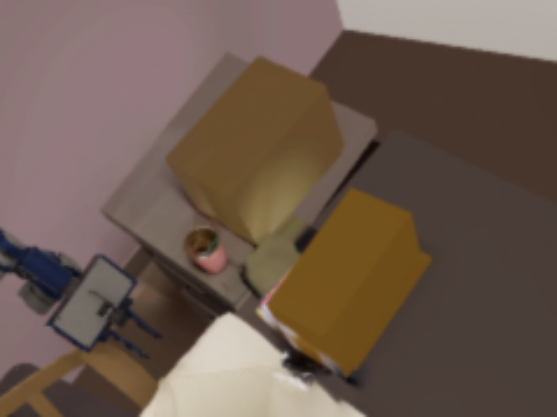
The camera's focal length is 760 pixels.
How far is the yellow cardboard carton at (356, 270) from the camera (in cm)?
142.9
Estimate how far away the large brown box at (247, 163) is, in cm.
169.1
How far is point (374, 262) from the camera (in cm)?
133.9
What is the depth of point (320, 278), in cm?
135.8
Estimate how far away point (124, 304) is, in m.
1.355
